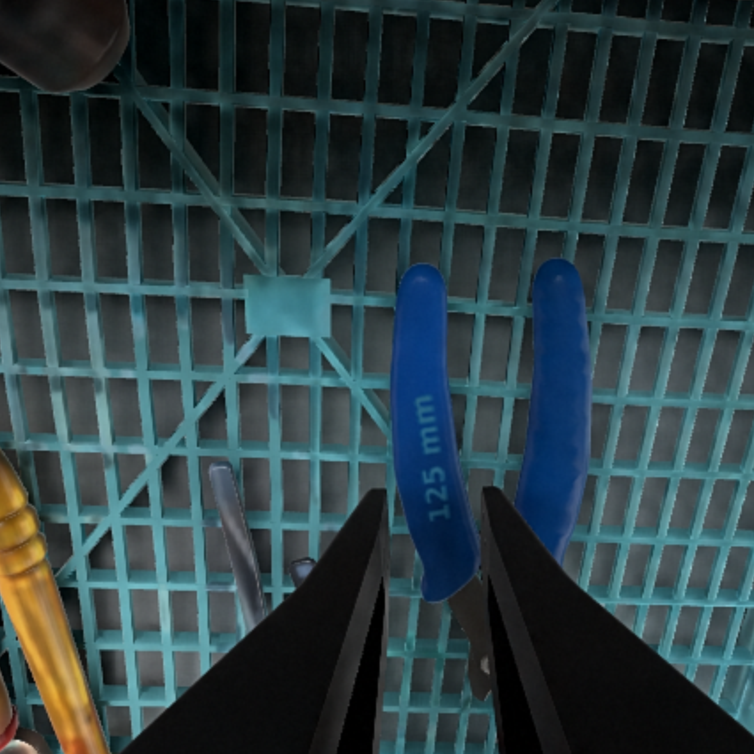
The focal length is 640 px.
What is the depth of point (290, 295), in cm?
13.3
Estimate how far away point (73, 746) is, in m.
0.16
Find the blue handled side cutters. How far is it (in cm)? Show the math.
Location: (428, 494)
Opposite edges: (397, 488), (464, 479)
Apparent span = sqrt((464 - 397)^2 + (488 - 479)^2) = 68 px
Physical span ≈ 1.5 cm
Distance = focal length * physical span / apparent span = 640 * 1.5 / 68 = 14.1 cm
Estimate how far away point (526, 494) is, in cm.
14.4
